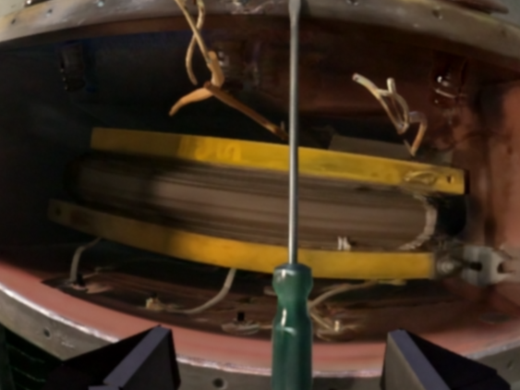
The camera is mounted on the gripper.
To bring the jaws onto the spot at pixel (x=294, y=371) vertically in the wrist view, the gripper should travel 7.9 cm down.
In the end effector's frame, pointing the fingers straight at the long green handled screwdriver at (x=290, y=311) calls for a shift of 0.4 cm right and 3.1 cm down.
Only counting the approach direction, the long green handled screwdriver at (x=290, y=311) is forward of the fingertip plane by 10.2 cm.
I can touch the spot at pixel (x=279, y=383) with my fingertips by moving 0.5 cm left, 9.1 cm down and 9.0 cm forward.
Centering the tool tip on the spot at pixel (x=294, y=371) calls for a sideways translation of 0.6 cm right.
